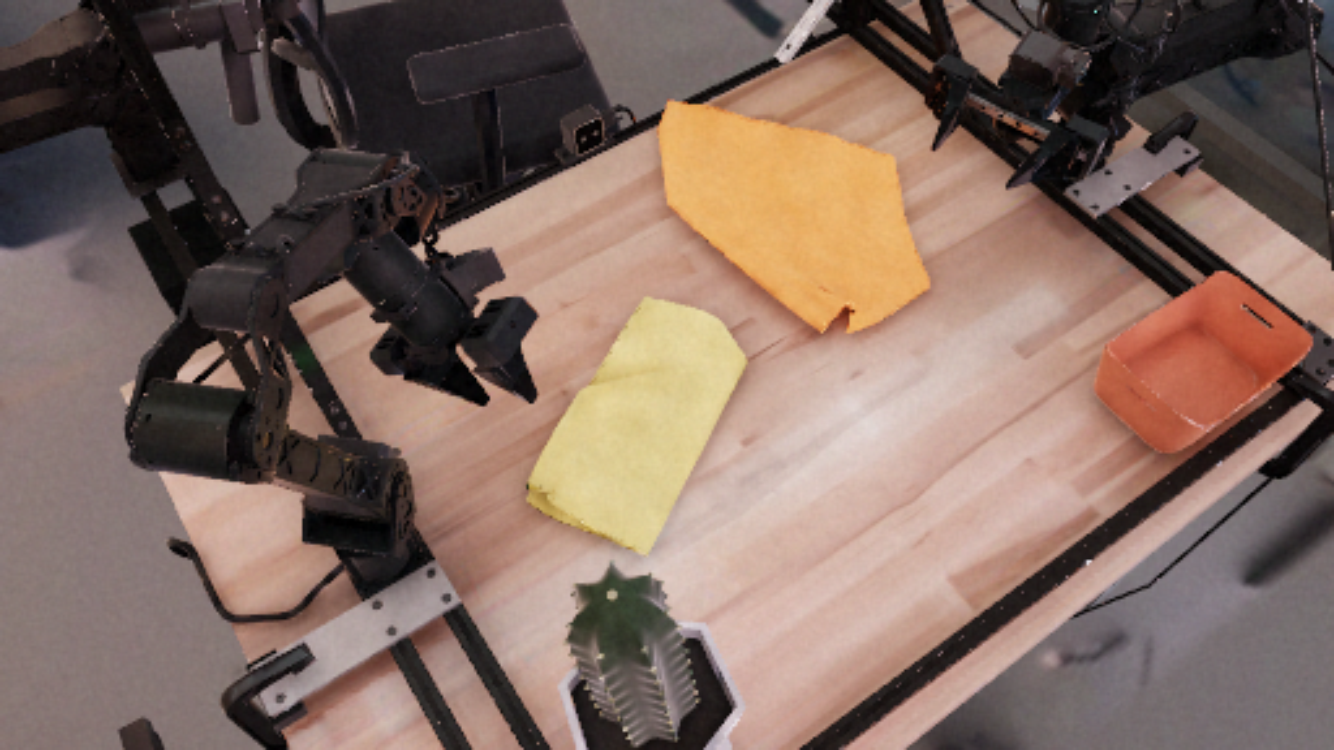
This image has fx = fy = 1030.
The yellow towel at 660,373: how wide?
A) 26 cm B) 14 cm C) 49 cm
B
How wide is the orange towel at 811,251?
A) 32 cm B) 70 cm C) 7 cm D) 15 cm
A
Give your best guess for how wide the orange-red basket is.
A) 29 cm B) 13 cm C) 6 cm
B
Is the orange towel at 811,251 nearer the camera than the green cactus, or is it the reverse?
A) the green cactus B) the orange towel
A
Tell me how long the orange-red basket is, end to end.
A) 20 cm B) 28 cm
A
